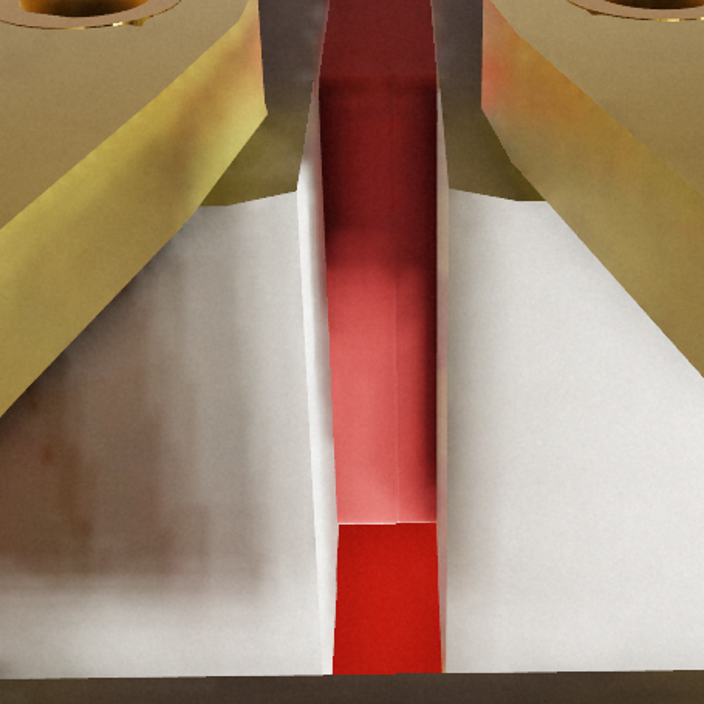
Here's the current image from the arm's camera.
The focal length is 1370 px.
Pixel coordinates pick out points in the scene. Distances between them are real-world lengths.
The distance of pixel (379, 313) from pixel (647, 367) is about 1.7 centimetres.
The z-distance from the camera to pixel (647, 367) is 4.2 centimetres.
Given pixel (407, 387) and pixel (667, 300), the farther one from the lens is pixel (407, 387).
